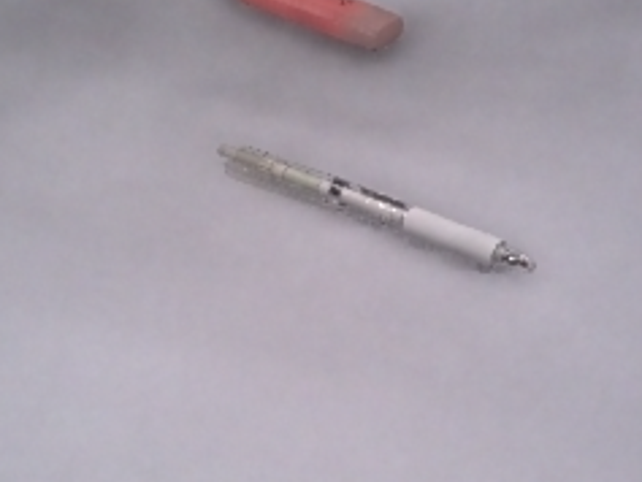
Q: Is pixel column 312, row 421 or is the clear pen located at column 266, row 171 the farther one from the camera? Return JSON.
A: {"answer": "clear pen located at column 266, row 171"}
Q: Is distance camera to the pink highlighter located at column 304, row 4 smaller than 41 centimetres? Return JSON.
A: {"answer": false}
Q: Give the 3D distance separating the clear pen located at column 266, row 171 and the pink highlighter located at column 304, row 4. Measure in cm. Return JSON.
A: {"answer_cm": 14.0}
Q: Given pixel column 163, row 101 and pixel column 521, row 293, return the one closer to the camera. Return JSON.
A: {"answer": "pixel column 521, row 293"}
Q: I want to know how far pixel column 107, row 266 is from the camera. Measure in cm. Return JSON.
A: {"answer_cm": 77.8}
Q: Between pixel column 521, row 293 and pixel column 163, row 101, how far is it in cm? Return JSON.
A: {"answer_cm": 20.5}
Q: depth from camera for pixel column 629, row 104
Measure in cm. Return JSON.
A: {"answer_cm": 88.3}
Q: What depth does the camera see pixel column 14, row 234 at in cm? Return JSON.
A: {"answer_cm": 79.8}
